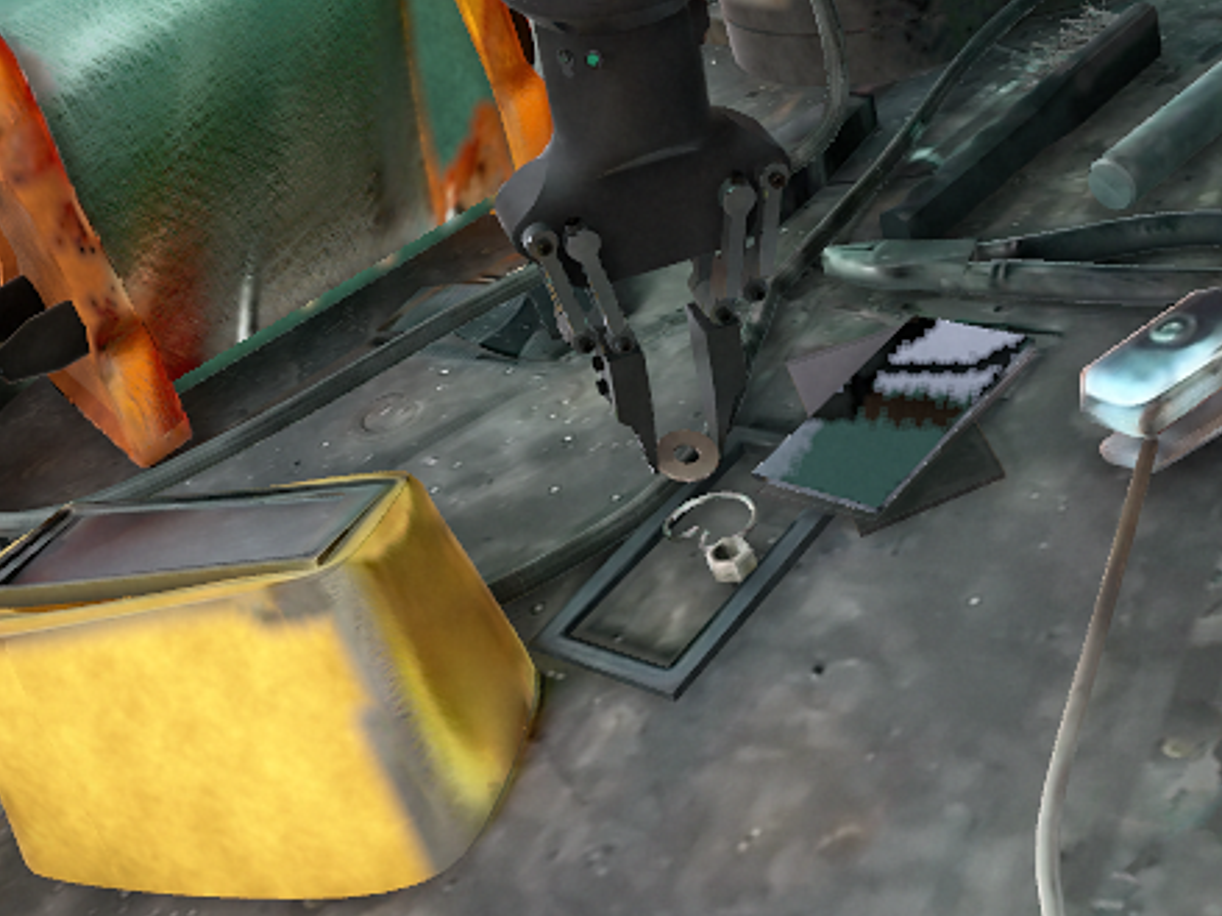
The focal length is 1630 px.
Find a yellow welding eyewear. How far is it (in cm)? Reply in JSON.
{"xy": [313, 675], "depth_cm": 45.4}
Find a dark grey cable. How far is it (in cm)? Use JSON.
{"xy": [232, 438], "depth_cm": 61.8}
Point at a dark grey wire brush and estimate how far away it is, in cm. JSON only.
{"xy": [939, 196], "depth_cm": 67.1}
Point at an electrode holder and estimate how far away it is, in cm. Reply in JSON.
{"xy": [1159, 410], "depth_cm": 49.6}
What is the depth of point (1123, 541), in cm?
46.3
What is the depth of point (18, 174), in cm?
62.0
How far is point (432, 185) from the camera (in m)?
0.746
